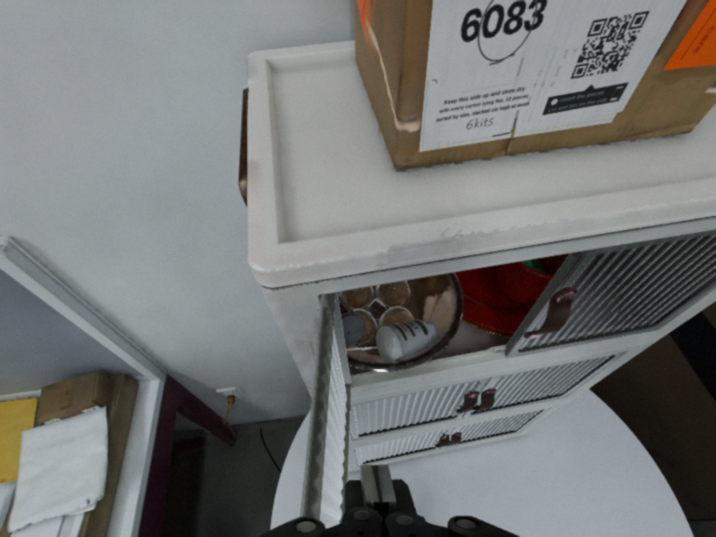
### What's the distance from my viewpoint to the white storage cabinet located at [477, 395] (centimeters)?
52.8 cm.

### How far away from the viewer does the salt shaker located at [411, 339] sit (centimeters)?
Roughly 40.2 cm from the viewpoint.

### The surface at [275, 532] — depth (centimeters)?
Maybe 10.3 cm.

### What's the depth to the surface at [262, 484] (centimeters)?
I'd say 151.8 cm.

